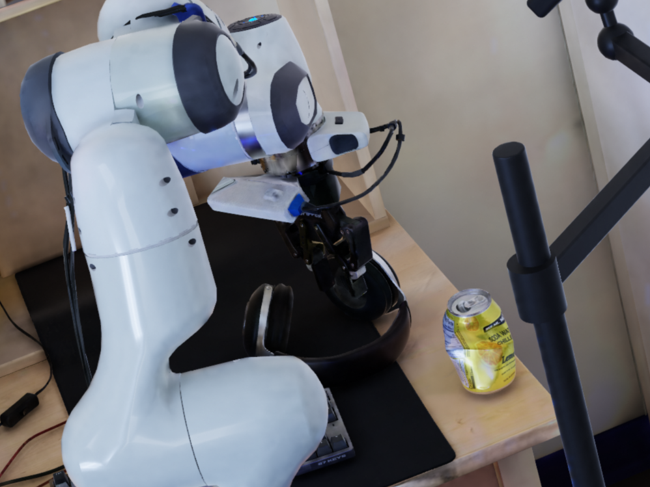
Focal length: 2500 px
Question: distance camera the black inline switch near (10,415)
Use m. Tell me briefly.
Answer: 3.20 meters, roughly.

Question: Looking at this photo, would you say the point at (61,179) is nearer to the camera than the point at (46,129)?
Answer: No

Question: What's the depth of the point at (483,48) in this frame, in m? Tell me briefly.
Answer: About 3.69 meters from the camera.

Question: Depth of the point at (166,283) from the viewer, in m? Answer in a sentence.
Answer: I'd say 2.29 meters.

Question: Which is farther from the spot the photo was taken from, the point at (396,276) or the point at (254,358)? Answer in a sentence.
Answer: That's the point at (396,276).

Question: does the camera sit more than 1 meter from the point at (210,458)
Answer: Yes

Question: How distant is the black inline switch near (10,415) from the point at (166,283), in m? Tell me briefly.
Answer: Approximately 0.96 meters.

